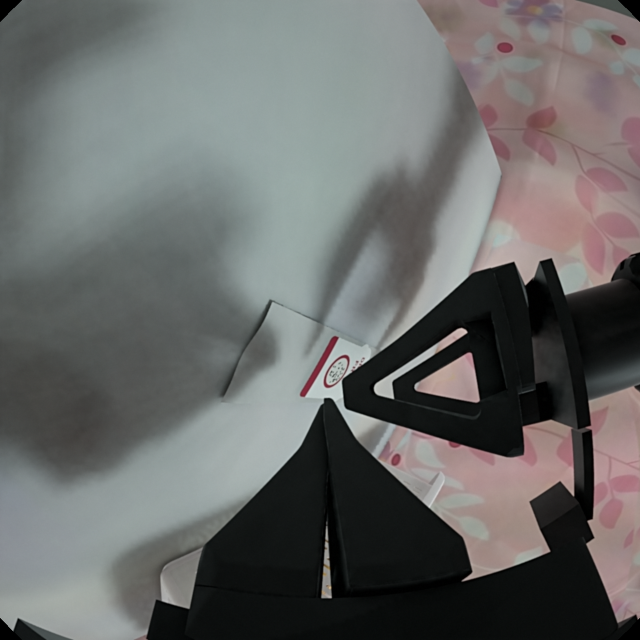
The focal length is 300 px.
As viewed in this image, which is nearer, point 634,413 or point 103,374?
point 103,374

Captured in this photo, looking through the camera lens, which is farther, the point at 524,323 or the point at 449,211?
the point at 449,211

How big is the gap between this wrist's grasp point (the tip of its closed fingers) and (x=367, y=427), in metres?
0.224

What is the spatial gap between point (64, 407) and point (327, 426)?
81mm

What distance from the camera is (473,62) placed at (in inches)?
11.37

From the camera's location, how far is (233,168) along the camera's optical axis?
0.252 feet

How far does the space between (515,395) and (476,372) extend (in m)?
0.019

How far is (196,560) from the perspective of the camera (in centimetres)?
15.1

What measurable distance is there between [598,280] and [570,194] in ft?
0.345

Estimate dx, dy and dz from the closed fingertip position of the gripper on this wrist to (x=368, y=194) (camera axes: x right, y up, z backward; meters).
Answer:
(0.020, 0.093, -0.018)

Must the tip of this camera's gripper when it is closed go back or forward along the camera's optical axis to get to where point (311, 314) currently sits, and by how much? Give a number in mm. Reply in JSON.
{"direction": "forward", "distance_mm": 28}

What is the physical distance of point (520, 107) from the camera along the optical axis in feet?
0.876

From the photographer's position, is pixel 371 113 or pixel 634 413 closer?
pixel 371 113

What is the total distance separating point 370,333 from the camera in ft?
0.654

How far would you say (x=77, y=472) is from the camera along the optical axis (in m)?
0.074

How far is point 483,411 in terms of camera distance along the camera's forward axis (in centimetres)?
8.7

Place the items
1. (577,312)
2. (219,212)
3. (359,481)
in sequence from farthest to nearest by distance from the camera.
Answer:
(577,312) → (219,212) → (359,481)

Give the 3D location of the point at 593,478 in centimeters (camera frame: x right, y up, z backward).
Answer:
(13.1, -7.6, -8.7)

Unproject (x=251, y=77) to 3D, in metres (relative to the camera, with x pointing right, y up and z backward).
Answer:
(-0.019, 0.068, -0.064)

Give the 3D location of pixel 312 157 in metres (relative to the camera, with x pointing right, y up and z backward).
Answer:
(-0.003, 0.057, -0.096)

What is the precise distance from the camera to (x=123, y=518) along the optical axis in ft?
0.325

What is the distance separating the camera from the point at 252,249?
97 mm

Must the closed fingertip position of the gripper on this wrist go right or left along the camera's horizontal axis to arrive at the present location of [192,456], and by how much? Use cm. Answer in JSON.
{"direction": "left", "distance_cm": 6.1}

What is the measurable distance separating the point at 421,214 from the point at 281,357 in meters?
0.127

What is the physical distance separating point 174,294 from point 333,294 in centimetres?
8.0

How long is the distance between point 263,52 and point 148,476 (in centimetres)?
16.0

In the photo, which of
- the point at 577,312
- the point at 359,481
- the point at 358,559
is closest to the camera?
the point at 358,559
